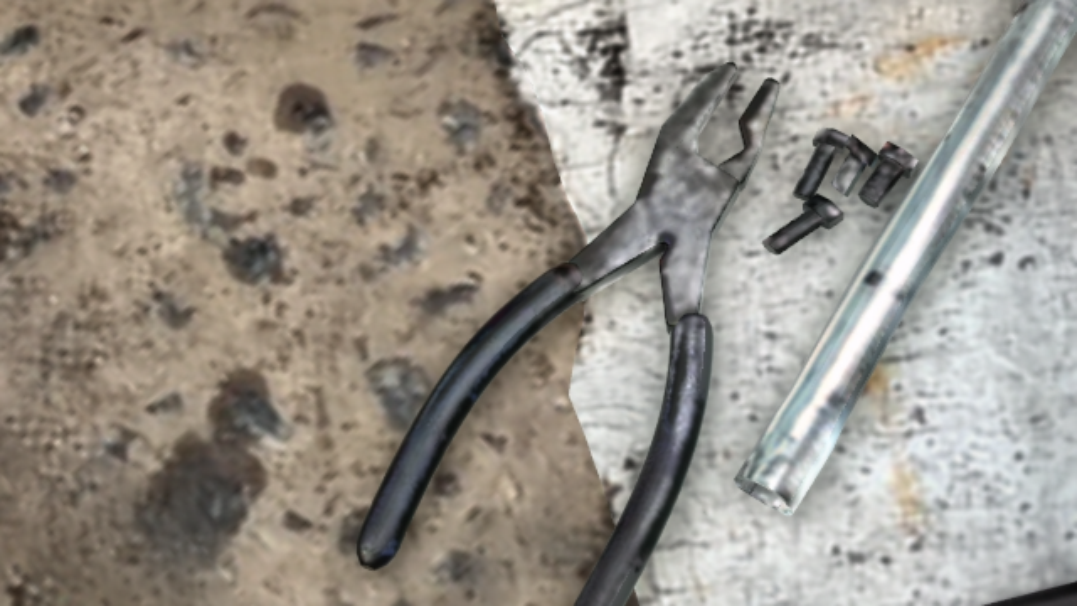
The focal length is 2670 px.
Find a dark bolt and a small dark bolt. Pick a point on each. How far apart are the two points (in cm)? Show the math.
Dark bolt: at (891, 165), depth ≈ 68.5 cm
Small dark bolt: at (818, 164), depth ≈ 69.1 cm
Difference in the image plane ≈ 1.8 cm
Depth difference = 69.1 - 68.5 = 0.6 cm
Straight-line distance = √(difference in the image plane² + depth difference²) = √(1.8² + 0.6²) = 1.9 cm
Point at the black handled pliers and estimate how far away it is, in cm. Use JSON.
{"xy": [687, 199], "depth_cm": 68.8}
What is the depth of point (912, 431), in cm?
67.1
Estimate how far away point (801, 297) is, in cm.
68.6
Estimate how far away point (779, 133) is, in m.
0.703
